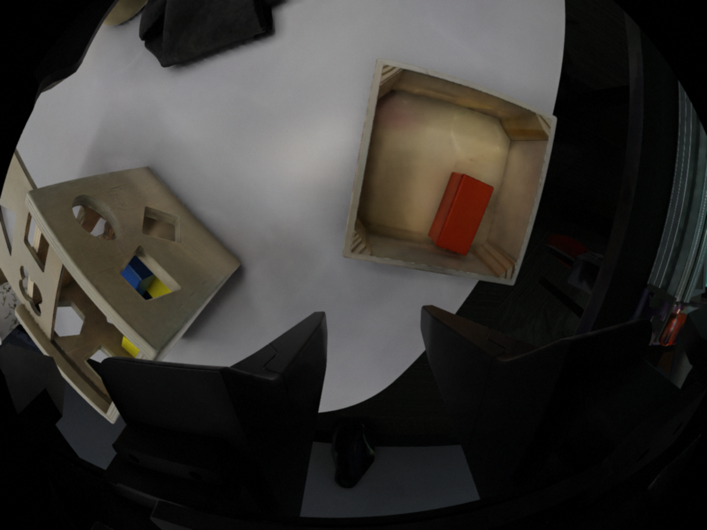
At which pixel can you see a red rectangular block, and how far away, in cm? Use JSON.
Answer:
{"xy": [454, 207], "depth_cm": 20.7}

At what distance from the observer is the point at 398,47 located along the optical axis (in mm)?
190

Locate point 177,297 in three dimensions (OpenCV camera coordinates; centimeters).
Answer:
(-11.5, 2.1, 16.6)

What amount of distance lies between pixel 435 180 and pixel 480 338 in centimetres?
18.3

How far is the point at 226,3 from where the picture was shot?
15.3 centimetres

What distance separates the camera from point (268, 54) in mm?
192

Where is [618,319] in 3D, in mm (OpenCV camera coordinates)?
(221, 46, 169)

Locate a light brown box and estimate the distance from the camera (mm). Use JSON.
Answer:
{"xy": [482, 142], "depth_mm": 213}

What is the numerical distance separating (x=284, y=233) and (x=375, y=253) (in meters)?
0.094

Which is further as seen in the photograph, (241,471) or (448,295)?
(448,295)

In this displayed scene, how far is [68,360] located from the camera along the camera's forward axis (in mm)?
157

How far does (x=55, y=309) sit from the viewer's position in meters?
0.138

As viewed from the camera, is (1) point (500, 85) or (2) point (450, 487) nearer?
(1) point (500, 85)

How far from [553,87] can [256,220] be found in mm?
306

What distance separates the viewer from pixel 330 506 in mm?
987

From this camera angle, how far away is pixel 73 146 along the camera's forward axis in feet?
0.687

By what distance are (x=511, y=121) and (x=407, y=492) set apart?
59.08 inches

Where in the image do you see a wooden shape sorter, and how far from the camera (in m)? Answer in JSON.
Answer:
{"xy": [96, 265], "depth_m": 0.123}

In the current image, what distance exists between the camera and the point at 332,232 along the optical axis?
0.816ft

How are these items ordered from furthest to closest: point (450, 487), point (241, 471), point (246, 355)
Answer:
point (450, 487) → point (246, 355) → point (241, 471)
